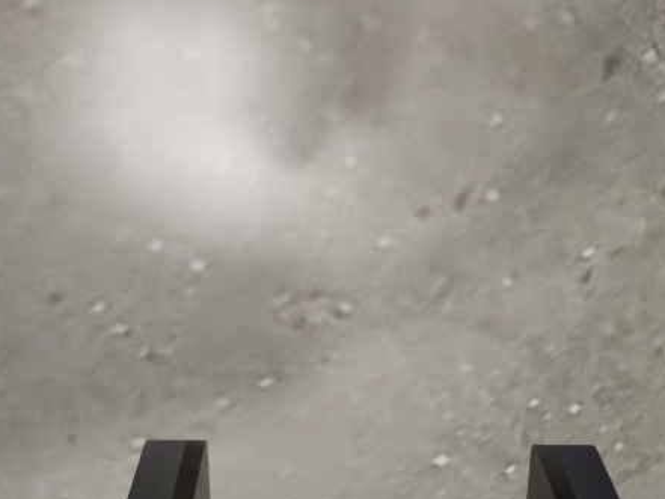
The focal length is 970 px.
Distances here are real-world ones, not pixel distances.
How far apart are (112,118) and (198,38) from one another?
0.92 inches

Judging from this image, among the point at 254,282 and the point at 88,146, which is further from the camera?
the point at 254,282

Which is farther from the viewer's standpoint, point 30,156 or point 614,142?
point 614,142

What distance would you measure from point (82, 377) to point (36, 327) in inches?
0.61

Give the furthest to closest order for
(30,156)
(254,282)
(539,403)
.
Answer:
(539,403)
(254,282)
(30,156)

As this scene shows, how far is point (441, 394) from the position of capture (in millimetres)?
238

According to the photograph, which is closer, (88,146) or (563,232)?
(88,146)

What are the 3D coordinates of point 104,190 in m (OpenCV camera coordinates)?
(-0.046, -0.012, 0.198)

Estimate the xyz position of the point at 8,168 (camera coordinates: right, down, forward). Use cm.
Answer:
(-6.4, -1.6, 19.1)

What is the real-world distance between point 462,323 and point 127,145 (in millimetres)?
89

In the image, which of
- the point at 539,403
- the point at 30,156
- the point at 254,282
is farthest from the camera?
the point at 539,403

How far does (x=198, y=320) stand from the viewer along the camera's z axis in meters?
0.214

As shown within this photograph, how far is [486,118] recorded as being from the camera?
0.213 m

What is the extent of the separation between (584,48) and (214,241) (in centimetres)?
9.1

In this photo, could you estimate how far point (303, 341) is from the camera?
0.223 m

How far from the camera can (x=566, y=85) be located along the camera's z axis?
0.703 ft

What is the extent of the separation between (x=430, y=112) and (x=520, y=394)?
0.259ft

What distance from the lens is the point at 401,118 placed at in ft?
0.681

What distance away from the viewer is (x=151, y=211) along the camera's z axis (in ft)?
0.662

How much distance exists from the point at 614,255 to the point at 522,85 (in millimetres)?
51

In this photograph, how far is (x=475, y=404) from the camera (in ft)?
0.794

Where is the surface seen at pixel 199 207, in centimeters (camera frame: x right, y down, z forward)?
(-2.8, -0.9, 20.4)

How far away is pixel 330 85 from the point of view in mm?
201
